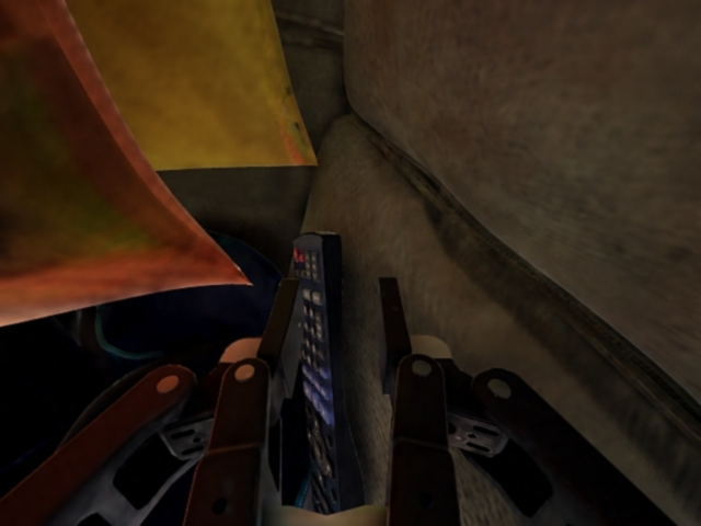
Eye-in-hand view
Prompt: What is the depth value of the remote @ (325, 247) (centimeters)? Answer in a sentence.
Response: Seen from the camera, the remote @ (325, 247) lies at a depth of 13.0 cm.

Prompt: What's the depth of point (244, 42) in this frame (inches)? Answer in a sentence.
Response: From where the picture was taken, point (244, 42) is about 4.6 in away.

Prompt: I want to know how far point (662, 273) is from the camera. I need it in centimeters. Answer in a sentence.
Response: From the viewpoint of this photo, point (662, 273) is 6.1 cm away.

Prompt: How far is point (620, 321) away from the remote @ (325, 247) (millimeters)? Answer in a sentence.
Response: The remote @ (325, 247) lies at a distance from point (620, 321) of about 102 mm.

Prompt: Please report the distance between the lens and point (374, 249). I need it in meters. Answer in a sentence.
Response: The z-distance from the camera to point (374, 249) is 0.157 m.

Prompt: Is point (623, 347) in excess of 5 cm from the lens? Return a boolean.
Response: True

